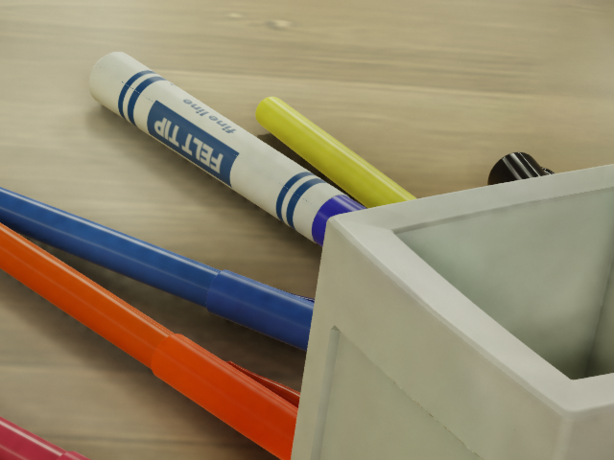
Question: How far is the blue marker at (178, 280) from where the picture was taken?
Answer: Somewhere near 548mm.

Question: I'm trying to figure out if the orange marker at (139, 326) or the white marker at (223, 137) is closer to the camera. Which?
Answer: the orange marker

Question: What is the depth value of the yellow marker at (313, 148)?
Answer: Its depth is about 618mm.

